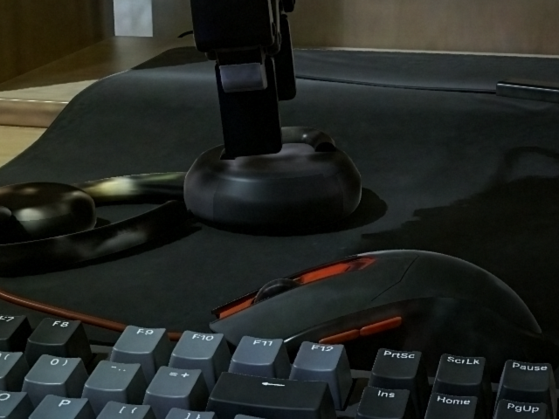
Question: quick check: the red cable at (38, 306) or the headphones at (263, 182) closer to cam?
Answer: The red cable

Question: Depth to pixel (257, 89), please. (Unit: cm)
Answer: 48cm

Question: What's nearer the camera in this picture, pixel (190, 107) or pixel (226, 418)?
Answer: Pixel (226, 418)

